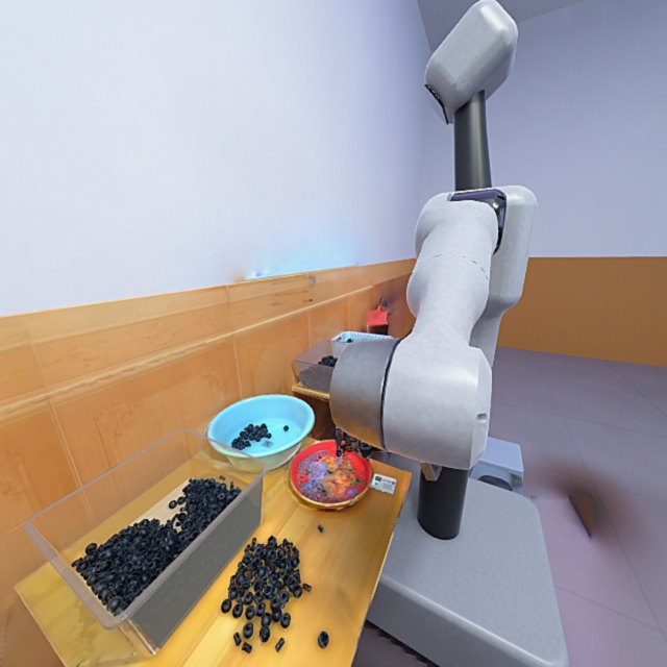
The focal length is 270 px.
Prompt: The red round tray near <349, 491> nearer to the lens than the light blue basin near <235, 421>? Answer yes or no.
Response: yes

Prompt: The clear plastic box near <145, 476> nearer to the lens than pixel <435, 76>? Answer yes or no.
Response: no

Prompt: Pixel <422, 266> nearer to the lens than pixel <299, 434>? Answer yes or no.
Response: yes

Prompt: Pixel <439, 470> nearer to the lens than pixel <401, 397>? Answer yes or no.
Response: no

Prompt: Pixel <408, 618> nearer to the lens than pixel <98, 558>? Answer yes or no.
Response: no

